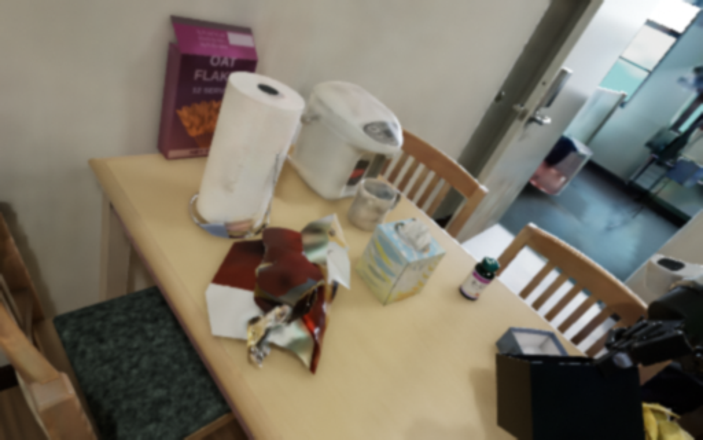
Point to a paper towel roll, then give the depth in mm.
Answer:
(236, 147), 751 mm

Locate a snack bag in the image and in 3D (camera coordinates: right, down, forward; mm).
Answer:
(289, 261), at (-103, 69, 684)

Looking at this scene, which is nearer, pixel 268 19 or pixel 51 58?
pixel 51 58

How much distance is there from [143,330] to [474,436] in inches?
28.50

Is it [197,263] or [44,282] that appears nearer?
[197,263]

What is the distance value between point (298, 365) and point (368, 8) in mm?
955

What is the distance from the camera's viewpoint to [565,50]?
5.737ft

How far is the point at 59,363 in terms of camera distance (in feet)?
2.81

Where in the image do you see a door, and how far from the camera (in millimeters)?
(614, 28), 1954 millimeters

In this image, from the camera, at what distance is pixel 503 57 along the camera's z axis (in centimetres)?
182.6

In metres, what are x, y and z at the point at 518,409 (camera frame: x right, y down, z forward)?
(0.235, 0.266, 0.584)

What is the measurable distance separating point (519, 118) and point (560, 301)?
103.6 centimetres

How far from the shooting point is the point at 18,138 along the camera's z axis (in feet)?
2.60

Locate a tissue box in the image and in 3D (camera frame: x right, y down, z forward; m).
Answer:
(394, 275), at (0.086, 0.110, 0.822)

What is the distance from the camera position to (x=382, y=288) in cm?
85.4

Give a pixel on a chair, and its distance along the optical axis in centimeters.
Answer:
(420,153), 139.4 centimeters

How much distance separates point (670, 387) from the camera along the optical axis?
1.88 meters

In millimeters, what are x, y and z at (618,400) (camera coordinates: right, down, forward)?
(355, 240, 553)

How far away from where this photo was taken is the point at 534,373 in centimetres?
55.6

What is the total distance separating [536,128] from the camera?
213.7cm

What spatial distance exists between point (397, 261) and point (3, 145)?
0.78 metres

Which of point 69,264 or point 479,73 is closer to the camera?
point 69,264
